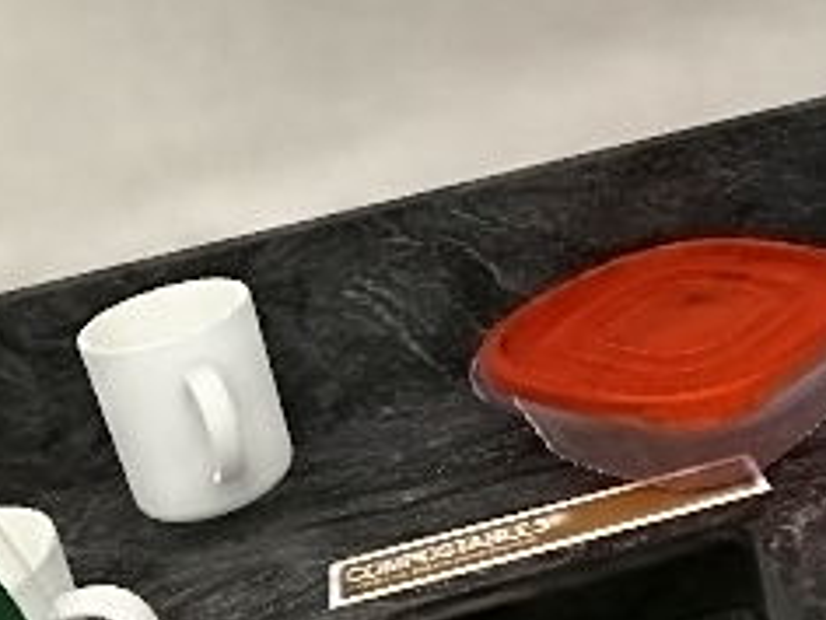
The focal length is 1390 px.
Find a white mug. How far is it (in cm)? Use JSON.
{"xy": [194, 401], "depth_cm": 60.4}
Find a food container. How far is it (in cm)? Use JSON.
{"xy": [677, 453], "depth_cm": 55.3}
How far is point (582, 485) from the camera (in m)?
0.592
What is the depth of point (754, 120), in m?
0.694
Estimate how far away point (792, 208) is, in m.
0.709
